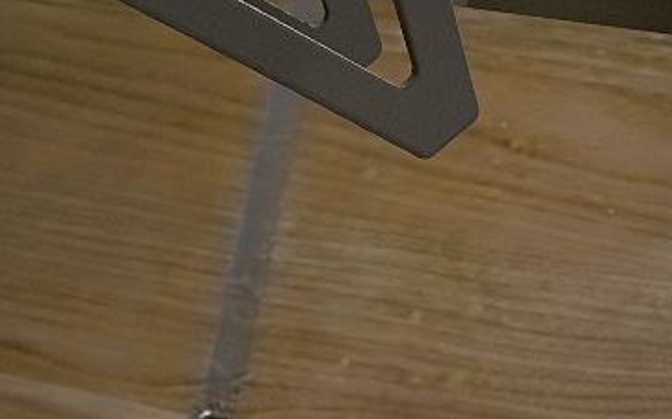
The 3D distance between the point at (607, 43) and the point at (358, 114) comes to 52 centimetres.
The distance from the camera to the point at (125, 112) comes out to 93 centimetres.
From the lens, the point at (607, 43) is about 86 centimetres away.
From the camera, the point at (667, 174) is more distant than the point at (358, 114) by 48 centimetres.
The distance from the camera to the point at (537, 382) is 83 centimetres.
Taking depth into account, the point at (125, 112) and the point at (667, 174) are 27 centimetres apart.
